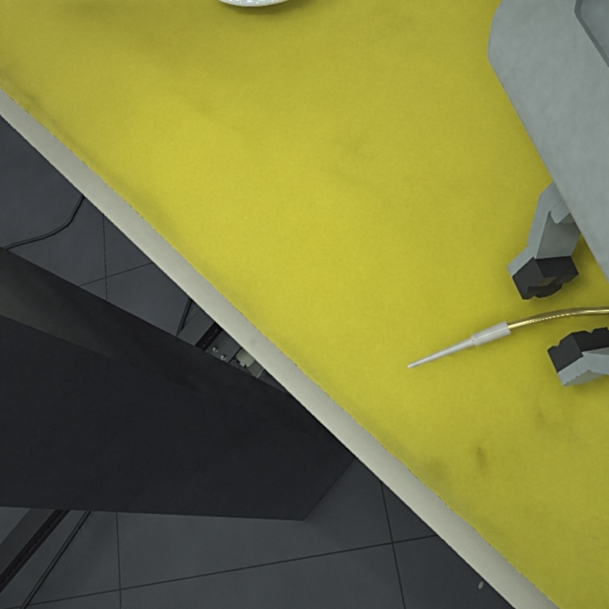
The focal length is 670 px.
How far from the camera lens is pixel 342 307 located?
0.303m

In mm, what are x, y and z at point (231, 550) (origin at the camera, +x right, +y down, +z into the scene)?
(-122, 410, 1115)

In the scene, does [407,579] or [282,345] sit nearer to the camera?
[282,345]

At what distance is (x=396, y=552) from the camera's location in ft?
3.364

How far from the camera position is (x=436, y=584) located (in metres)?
0.992

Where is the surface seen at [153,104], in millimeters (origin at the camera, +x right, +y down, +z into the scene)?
(-86, -114, 381)

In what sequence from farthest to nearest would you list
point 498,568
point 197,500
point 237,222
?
point 197,500
point 237,222
point 498,568

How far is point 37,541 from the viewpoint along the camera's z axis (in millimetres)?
1123

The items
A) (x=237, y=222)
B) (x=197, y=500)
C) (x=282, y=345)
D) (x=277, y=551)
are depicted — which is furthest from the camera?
(x=277, y=551)

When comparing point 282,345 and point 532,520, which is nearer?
point 532,520

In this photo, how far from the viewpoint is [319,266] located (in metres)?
0.313

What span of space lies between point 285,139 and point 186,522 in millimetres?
956

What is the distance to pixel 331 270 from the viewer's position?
1.018 feet

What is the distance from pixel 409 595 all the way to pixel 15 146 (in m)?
1.319

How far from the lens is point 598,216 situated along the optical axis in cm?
21.1

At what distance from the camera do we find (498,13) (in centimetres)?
24.1

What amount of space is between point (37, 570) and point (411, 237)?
1190 millimetres

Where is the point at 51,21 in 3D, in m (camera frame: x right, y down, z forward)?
(-0.164, -0.183, 0.434)

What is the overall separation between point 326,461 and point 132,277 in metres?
0.606

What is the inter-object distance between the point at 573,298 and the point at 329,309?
4.06 inches

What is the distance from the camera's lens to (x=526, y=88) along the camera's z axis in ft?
0.764

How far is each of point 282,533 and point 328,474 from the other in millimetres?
145

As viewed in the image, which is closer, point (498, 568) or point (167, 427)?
point (498, 568)
